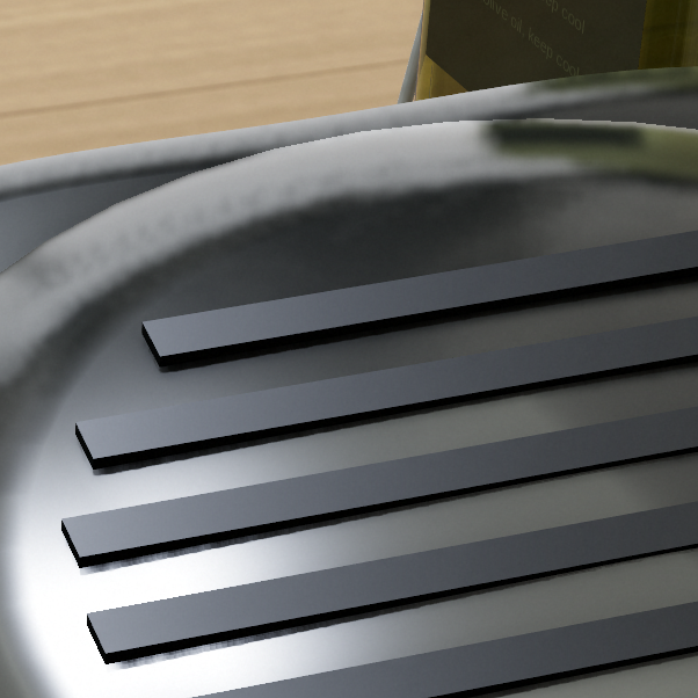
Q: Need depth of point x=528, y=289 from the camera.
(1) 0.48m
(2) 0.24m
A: (1) 0.48m
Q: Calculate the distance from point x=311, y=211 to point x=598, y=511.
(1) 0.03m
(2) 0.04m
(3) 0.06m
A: (3) 0.06m
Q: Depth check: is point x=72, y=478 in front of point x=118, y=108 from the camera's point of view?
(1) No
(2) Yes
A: (2) Yes
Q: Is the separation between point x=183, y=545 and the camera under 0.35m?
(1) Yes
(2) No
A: (2) No
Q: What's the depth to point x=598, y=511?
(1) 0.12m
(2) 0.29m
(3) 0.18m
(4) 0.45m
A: (4) 0.45m
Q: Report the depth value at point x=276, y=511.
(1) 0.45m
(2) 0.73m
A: (1) 0.45m
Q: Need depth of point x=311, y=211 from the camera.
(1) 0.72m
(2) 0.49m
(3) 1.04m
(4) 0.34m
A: (2) 0.49m
